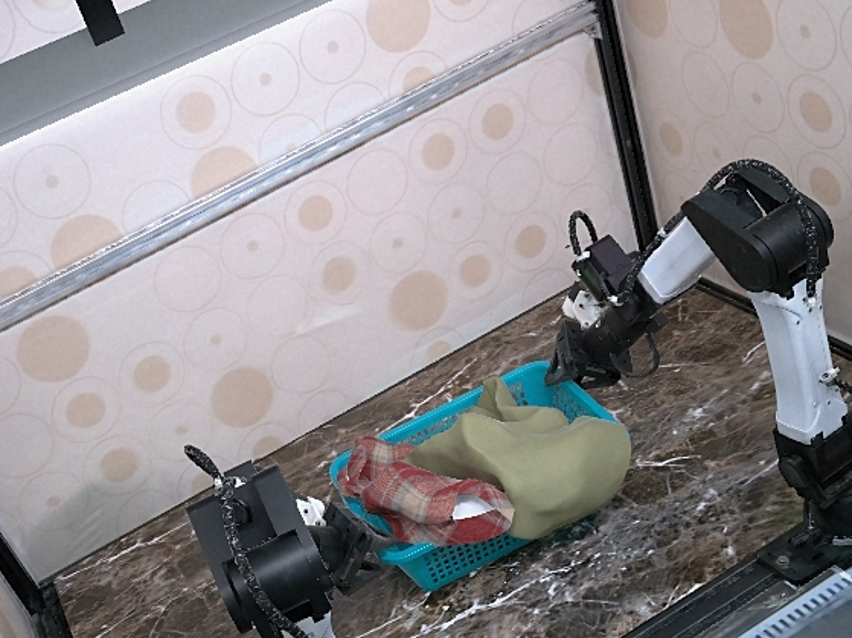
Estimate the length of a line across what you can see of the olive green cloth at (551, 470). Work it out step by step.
Physical size: about 20.5 cm
Opposite edges: (466, 413), (604, 506)
Apparent size = sqrt((604 - 466)^2 + (506 - 413)^2) = 166 px
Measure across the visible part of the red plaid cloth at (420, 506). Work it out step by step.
Physical size: about 9.2 cm
Opposite edges: (404, 541), (436, 473)
Apparent size = sqrt((436 - 404)^2 + (541 - 473)^2) = 75 px
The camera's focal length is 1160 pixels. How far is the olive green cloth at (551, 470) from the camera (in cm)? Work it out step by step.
Distance from the camera = focal length * physical size / apparent size = 1160 * 20.5 / 166 = 143.3 cm
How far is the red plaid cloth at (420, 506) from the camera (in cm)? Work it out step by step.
Distance from the camera = focal length * physical size / apparent size = 1160 * 9.2 / 75 = 142.3 cm
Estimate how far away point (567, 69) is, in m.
1.864
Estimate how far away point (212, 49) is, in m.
0.582
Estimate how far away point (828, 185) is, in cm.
157.5
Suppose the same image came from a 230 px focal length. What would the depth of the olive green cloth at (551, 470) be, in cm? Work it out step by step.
Distance from the camera = focal length * physical size / apparent size = 230 * 20.5 / 166 = 28.4 cm
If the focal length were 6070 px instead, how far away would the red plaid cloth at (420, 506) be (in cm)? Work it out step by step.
Distance from the camera = focal length * physical size / apparent size = 6070 * 9.2 / 75 = 744.6 cm
